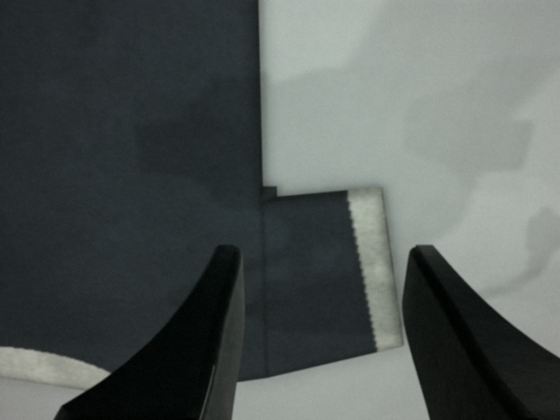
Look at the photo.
The side-to-side move that centers the gripper on the point at (1,281) is 14.5 cm to the left.
To line up with the point at (185,155), the gripper must shift left.
The lateral shift required before the jaws line up with the point at (13,133) is 11.9 cm to the left.
The point at (1,281) lies at roughly 28.2 cm from the camera.
